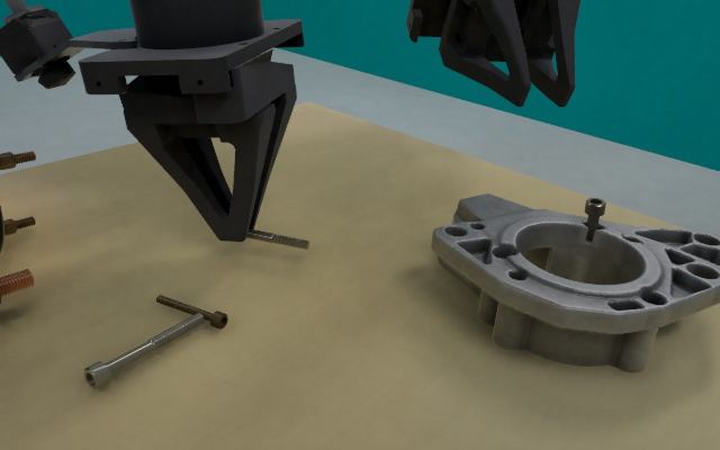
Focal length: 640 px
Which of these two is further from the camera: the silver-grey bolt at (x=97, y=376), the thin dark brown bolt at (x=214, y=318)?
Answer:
the thin dark brown bolt
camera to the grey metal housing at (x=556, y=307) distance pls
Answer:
9.8 in
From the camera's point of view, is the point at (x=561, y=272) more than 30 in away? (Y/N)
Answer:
N
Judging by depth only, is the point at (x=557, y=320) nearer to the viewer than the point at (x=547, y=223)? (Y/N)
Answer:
Y
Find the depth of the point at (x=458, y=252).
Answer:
11.2 in
